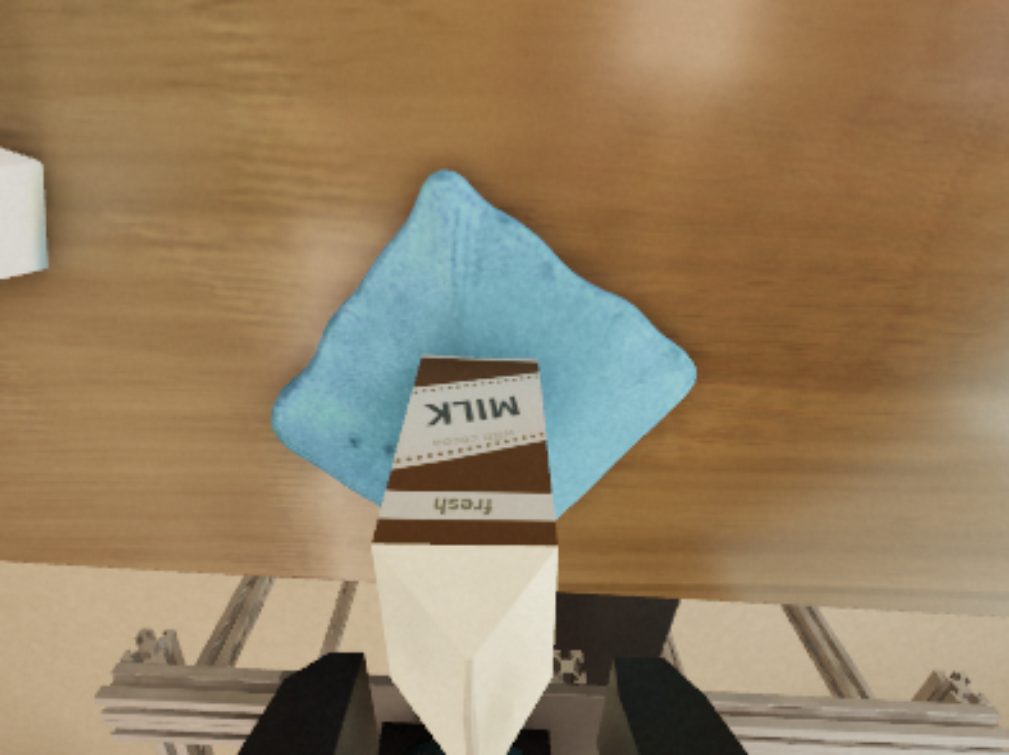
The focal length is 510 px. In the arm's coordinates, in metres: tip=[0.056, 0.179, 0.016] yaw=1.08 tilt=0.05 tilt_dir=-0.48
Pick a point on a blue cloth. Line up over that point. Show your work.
Blue cloth: pixel (434, 262)
Going straight down, the gripper lands at: (492, 417)
Gap right in the image ≈ -0.018 m
Gap up in the image ≈ 0.052 m
Image right, in the arm's axes = (cos(yaw), sin(yaw)) = (cos(1.08), sin(1.08)) = (0.471, 0.882)
Image up, in the arm's axes = (-sin(yaw), cos(yaw)) = (-0.882, 0.471)
Move = gap right × image right + gap up × image up = -0.018 × (0.471, 0.882) + 0.052 × (-0.882, 0.471) = (-0.054, 0.009) m
New position = tip + move = (0.056, 0.179) + (-0.054, 0.009) = (0.002, 0.188) m
Length of the move = √((-0.054)² + 0.009²) = 0.055 m
Lined up before the move (within 0.02 m)? 0.055 ≥ 0.02, so no
